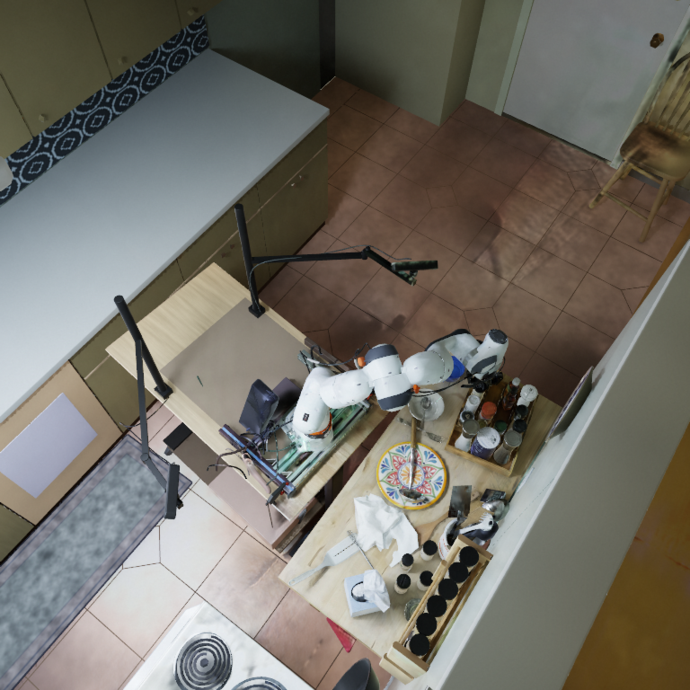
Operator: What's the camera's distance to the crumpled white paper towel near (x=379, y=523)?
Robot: 2.38 metres from the camera.
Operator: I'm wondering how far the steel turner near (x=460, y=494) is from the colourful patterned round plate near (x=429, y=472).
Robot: Somewhere around 0.30 metres.
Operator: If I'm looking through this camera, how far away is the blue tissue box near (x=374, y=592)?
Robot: Approximately 2.13 metres.
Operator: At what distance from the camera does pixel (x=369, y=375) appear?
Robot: It's 2.07 metres away.
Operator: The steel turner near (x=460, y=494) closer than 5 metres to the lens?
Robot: yep
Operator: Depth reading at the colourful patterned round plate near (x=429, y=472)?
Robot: That's 2.49 metres.
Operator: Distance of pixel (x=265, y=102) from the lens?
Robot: Roughly 3.47 metres from the viewpoint.
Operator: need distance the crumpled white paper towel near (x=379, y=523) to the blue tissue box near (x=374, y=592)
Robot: They're about 0.30 metres apart.
